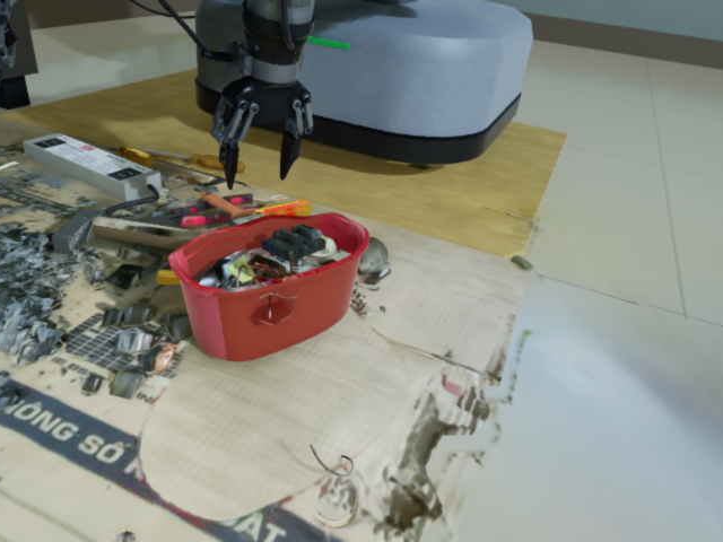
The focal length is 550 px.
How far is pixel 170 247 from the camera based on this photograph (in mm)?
670

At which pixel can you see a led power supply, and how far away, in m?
[99, 174], 0.782 m

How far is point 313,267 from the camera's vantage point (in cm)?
55.9

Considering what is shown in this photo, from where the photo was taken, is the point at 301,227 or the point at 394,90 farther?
the point at 394,90

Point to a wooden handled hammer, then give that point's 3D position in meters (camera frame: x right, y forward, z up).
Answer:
(158,237), at (-0.246, 0.662, 0.040)

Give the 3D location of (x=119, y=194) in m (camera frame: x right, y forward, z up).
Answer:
(-0.345, 0.777, 0.109)

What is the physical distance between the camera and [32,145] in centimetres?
84.7

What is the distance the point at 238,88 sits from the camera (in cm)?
54.7

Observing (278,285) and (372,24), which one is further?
(372,24)

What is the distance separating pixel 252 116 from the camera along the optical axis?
56.1 cm

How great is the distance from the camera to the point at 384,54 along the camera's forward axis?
2.722 ft

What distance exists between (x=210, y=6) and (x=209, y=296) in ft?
2.22

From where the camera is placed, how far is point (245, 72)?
0.54 m

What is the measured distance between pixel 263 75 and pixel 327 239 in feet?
0.59

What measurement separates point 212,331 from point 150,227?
237 mm

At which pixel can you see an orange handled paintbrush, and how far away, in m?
(211, 198), 0.761 m

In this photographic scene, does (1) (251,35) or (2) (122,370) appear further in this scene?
(1) (251,35)

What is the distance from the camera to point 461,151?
91.6 cm

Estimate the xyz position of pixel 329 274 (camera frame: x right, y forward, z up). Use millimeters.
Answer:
(-31, 524, -4)

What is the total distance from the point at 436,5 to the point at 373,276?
22.97 inches
